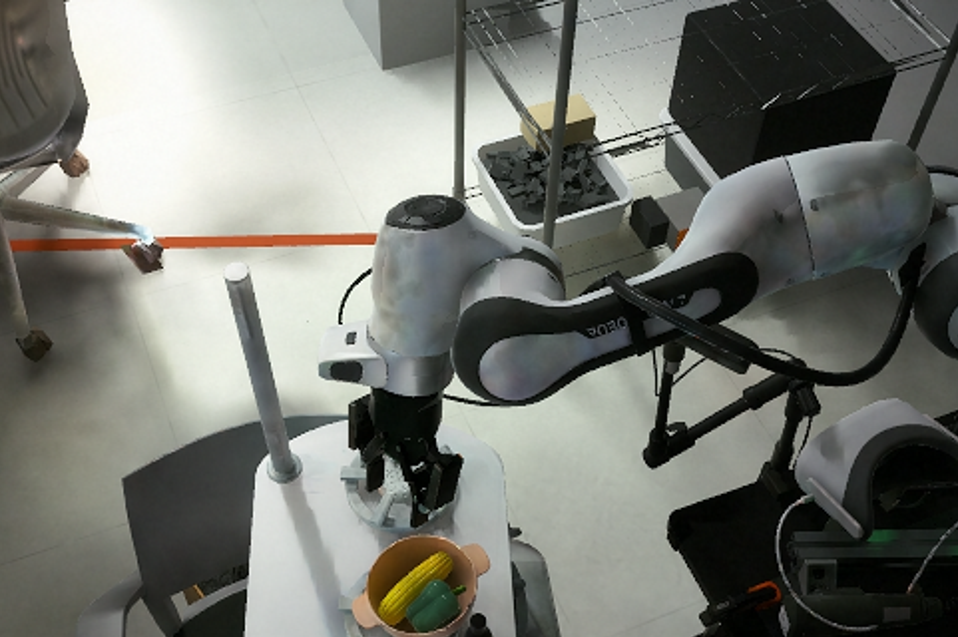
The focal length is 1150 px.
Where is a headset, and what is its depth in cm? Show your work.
Location: (841, 486)
Edge pixels: (816, 501), (943, 426)
Size in pixels = sqrt((943 - 816)**2 + (501 - 426)**2) = 147 px
Real size ~ 19.2 cm
Depth = focal length * real size / size in pixels = 1150 * 19.2 / 147 = 150.2 cm
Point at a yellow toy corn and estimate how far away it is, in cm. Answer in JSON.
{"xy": [397, 606], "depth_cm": 122.8}
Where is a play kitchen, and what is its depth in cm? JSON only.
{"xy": [257, 365], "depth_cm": 121.0}
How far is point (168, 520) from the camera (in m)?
1.536
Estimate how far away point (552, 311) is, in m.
0.946
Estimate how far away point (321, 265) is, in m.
2.798
